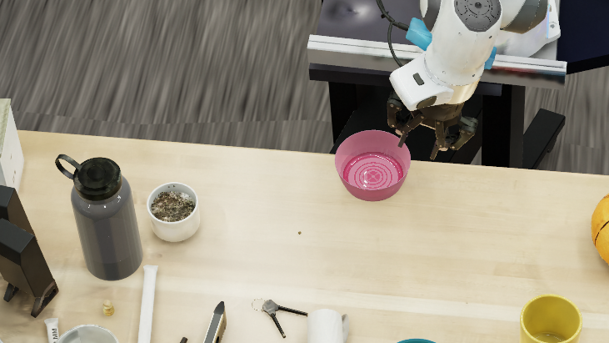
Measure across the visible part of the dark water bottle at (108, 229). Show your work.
Actual size ≈ 8.9 cm
Opposite edges: (79, 236), (137, 224)
Size in pixels = √((137 - 79)² + (236 - 224)²) = 59 px
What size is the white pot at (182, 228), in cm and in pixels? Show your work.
Actual size ≈ 9.2 cm
Opposite edges: (167, 182), (181, 240)
Size in pixels = √((181 - 167)² + (240 - 182)²) = 60 px
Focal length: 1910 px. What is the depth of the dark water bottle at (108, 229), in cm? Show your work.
Depth = focal length × actual size / size in pixels = 1910 × 8.9 / 59 = 288.1 cm
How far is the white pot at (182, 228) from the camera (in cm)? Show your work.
Depth = focal length × actual size / size in pixels = 1910 × 9.2 / 60 = 292.9 cm
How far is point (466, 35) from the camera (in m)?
2.653
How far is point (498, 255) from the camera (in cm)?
290.3
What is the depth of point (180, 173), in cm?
305.2
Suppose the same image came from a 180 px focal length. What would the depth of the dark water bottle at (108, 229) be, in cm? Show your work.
Depth = focal length × actual size / size in pixels = 180 × 8.9 / 59 = 27.2 cm
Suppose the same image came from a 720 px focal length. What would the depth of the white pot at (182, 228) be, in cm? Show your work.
Depth = focal length × actual size / size in pixels = 720 × 9.2 / 60 = 110.4 cm
